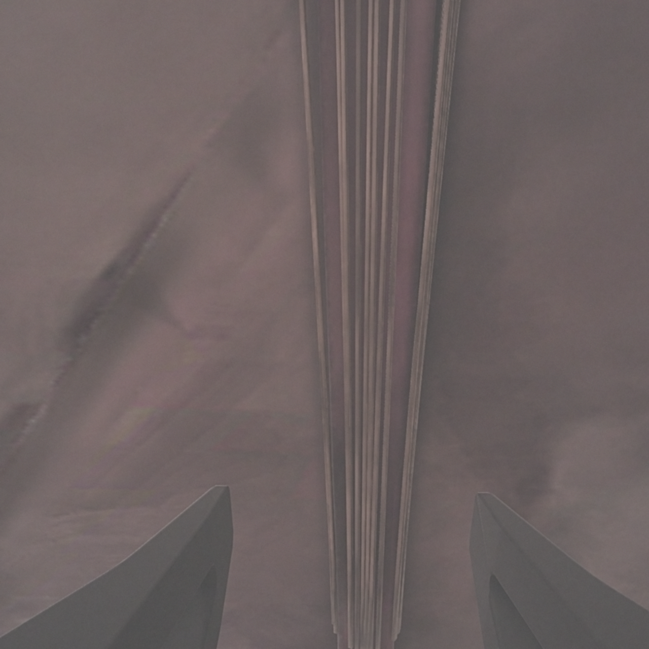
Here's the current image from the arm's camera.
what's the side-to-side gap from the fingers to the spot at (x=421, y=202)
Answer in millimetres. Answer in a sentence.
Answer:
Compared with the fingertips, the spot at (x=421, y=202) sits off to the side by 20mm right.
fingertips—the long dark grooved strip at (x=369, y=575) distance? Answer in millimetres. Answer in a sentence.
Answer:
The long dark grooved strip sits 119mm from the gripper's fingertips.
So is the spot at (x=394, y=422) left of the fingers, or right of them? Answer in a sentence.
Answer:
To reach the spot at (x=394, y=422), the hand has to go right.
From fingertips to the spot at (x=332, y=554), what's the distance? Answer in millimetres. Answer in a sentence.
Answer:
The spot at (x=332, y=554) sits 121mm from the gripper's fingertips.
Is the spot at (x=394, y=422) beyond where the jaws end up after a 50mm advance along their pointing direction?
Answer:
yes
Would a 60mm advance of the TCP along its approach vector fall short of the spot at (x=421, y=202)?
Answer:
yes
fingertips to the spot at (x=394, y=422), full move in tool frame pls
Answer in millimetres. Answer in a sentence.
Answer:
The hand-frame displacement from the fingertips to the spot at (x=394, y=422) is 16mm right, 26mm down and 72mm forward.
